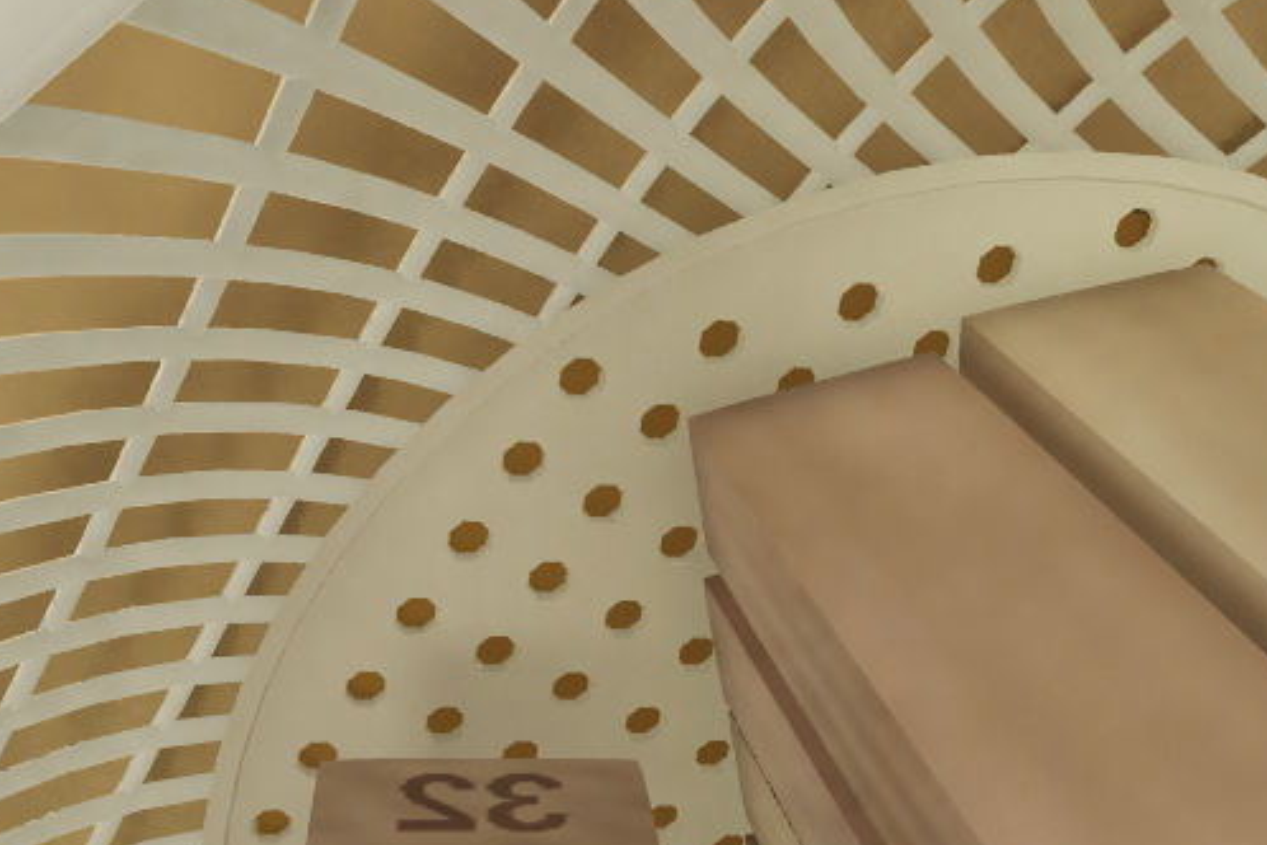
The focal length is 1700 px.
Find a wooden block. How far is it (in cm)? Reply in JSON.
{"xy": [1041, 752], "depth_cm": 9.6}
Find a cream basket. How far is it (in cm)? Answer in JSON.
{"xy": [555, 579], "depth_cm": 15.0}
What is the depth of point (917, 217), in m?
0.134
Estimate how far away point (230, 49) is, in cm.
6.8
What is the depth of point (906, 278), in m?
0.137
